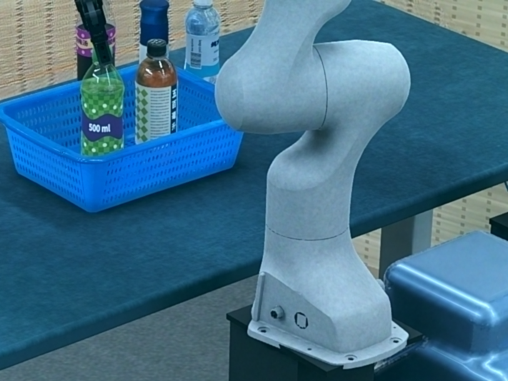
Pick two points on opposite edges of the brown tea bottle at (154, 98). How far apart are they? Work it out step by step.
True size: about 6.4 cm
Opposite edges: (135, 98), (177, 98)
Apparent size = 177 - 135 = 42 px
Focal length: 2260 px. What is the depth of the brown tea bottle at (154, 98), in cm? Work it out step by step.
Depth = focal length * true size / apparent size = 2260 * 6.4 / 42 = 344.4 cm
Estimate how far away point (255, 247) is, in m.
3.251
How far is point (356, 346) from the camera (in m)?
2.943
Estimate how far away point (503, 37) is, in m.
4.446
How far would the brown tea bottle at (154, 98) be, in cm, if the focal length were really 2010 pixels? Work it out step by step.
Depth = focal length * true size / apparent size = 2010 * 6.4 / 42 = 306.3 cm
